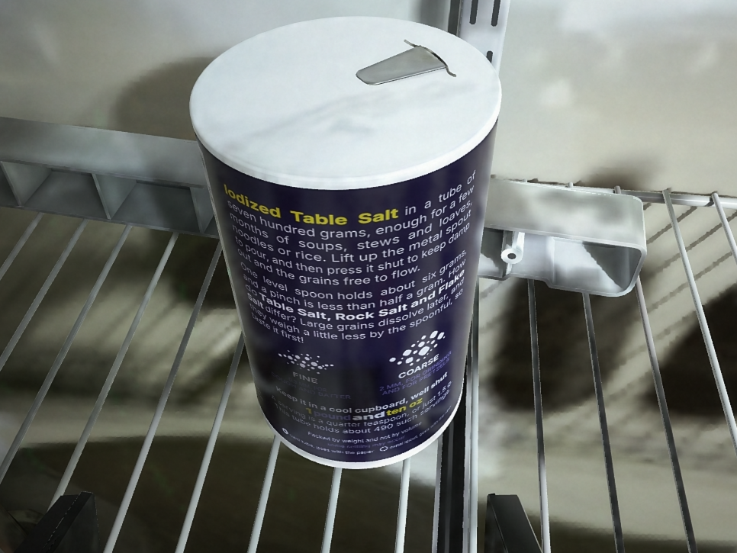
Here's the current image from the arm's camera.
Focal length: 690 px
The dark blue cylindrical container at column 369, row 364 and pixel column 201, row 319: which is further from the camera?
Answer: pixel column 201, row 319
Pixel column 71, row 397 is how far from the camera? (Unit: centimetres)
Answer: ~66.2 cm
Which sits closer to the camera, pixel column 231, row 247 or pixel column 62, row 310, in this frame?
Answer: pixel column 231, row 247
